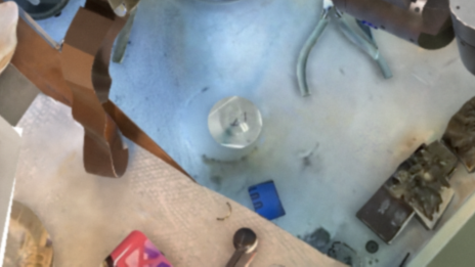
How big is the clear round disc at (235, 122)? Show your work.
True span ~ 5.0 cm
Opposite edges: (208, 122), (261, 122)
Span in pixels = 261 - 208 = 53 px
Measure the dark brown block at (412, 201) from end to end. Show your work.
True span ~ 10.1 cm
Opposite edges: (380, 238), (454, 155)
Span in pixels = sqrt((454 - 380)**2 + (238 - 155)**2) = 111 px
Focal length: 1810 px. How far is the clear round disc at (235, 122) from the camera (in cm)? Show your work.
Distance = focal length * true span / span in pixels = 1810 * 5.0 / 53 = 170.8 cm
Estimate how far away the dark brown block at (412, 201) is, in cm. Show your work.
Distance = focal length * true span / span in pixels = 1810 * 10.1 / 111 = 164.7 cm
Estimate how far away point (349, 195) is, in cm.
165.7
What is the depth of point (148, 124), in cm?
165.7
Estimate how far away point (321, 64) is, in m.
1.693
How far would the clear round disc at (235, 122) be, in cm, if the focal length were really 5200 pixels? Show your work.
Distance = focal length * true span / span in pixels = 5200 * 5.0 / 53 = 490.6 cm
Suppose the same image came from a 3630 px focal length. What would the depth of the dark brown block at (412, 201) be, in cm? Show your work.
Distance = focal length * true span / span in pixels = 3630 * 10.1 / 111 = 330.3 cm
